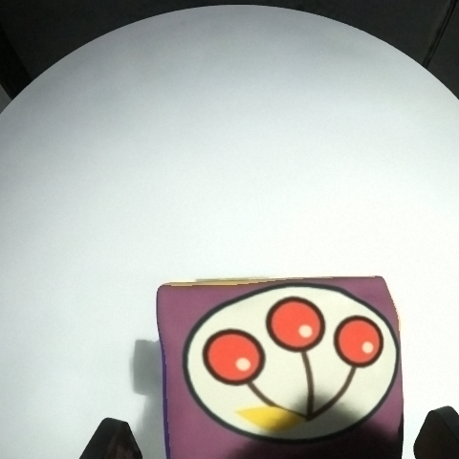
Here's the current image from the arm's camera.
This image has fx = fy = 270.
How far sideways must you move the gripper to be aligned with the surface at x=49, y=337?
(a) right by 22.4 centimetres (b) left by 22.4 centimetres
b
Are the gripper and the surface at x=240, y=193 aligned to within 4.6 centimetres?
(a) No (b) Yes
a
What about the surface at x=137, y=122, within 87 centimetres of the jaw tips?
(a) No (b) Yes
b
